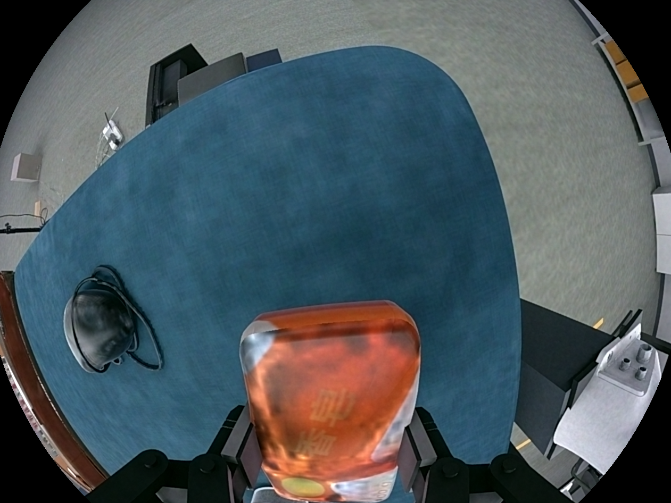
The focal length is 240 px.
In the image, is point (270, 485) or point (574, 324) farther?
point (574, 324)

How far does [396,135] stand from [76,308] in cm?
26.7

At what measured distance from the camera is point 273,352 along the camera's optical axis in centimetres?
6.4

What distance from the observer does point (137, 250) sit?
13.5 cm

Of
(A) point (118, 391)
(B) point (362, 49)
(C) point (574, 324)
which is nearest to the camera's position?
(B) point (362, 49)

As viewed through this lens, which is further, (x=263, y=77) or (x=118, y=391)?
(x=118, y=391)

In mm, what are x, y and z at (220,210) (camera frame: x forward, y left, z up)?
(132, 69, 25)

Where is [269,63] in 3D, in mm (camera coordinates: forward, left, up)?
(545, 195, 560)

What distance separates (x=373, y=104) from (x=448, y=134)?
0.050 metres

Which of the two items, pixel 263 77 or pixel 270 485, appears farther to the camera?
pixel 270 485

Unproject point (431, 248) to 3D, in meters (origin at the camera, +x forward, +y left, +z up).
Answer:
(0.134, -0.056, 0.002)

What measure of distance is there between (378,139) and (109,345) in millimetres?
236

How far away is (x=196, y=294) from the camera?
13.7 centimetres

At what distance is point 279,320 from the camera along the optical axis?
69mm

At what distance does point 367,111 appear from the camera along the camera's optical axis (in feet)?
0.418

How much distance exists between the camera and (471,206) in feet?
0.432

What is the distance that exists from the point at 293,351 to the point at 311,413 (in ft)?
0.078

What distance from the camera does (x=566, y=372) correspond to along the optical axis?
0.173 meters

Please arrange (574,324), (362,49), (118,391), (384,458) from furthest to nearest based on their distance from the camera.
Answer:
(574,324) → (118,391) → (362,49) → (384,458)

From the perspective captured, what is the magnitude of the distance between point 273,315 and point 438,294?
4.06 inches

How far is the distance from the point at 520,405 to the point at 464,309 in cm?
30.5

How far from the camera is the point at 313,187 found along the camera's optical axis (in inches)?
5.17

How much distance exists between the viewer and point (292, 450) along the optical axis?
66 mm
